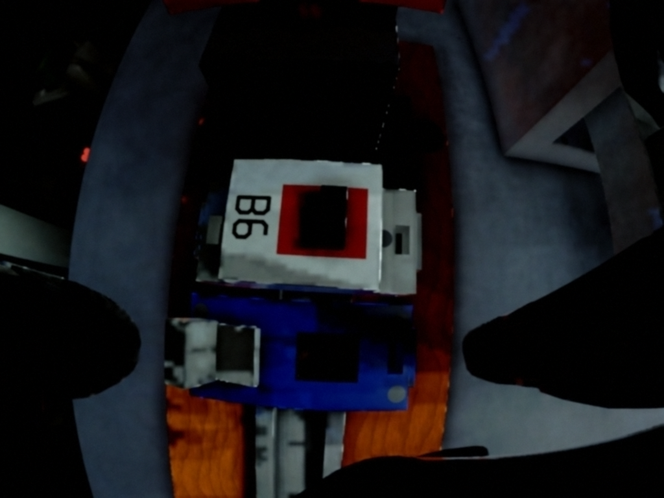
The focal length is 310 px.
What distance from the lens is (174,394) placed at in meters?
0.12

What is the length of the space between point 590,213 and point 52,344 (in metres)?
0.24

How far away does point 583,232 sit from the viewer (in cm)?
13.9

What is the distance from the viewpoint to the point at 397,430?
11.4cm

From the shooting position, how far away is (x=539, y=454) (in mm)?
26

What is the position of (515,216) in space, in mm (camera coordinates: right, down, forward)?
(93, -17, 140)

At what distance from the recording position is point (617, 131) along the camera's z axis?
0.09 meters

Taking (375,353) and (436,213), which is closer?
(375,353)

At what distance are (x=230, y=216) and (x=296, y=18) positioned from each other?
54 mm

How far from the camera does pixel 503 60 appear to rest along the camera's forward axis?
129mm

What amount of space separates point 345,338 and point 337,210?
5.2cm

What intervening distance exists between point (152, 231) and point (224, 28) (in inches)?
4.44

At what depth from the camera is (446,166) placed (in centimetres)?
13.5

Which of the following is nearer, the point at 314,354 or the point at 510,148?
the point at 314,354

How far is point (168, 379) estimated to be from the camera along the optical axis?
0.248 feet

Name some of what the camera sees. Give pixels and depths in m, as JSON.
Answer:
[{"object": "white boxy module", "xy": [276, 212], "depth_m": 0.085}]

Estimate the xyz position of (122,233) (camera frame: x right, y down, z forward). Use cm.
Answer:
(-10.8, -0.8, 13.6)

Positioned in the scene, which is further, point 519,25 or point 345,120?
point 519,25
